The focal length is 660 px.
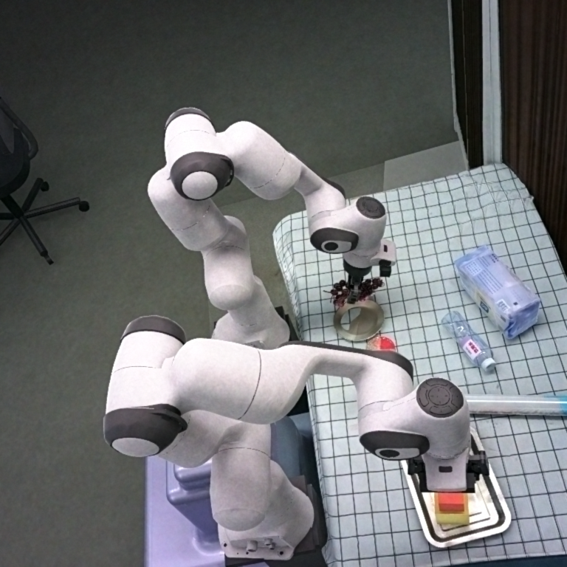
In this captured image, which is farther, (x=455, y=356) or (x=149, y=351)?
(x=455, y=356)

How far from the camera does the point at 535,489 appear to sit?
55.70 inches

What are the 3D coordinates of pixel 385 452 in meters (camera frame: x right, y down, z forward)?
(0.162, 0.269, 1.046)

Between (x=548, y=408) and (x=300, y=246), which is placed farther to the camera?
(x=300, y=246)

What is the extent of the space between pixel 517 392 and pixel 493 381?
0.195 feet

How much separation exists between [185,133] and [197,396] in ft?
1.846

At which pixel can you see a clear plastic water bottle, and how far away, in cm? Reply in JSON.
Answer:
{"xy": [477, 343], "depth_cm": 159.7}

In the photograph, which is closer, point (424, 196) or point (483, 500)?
point (483, 500)

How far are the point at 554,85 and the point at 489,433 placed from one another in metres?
0.823

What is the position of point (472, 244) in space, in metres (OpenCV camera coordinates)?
(0.530, -0.109, 1.847)

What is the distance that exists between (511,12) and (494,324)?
75.6 centimetres

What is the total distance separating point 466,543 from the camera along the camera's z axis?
4.540 ft

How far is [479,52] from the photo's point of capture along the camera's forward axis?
185.3 centimetres

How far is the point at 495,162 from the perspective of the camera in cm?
201.1

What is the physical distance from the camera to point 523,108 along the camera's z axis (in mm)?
1716

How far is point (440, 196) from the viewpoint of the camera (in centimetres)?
198.3

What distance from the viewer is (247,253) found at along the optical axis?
60.58 inches

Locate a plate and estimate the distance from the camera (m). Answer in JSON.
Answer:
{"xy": [356, 331], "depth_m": 1.765}

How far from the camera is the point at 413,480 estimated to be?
4.839 ft
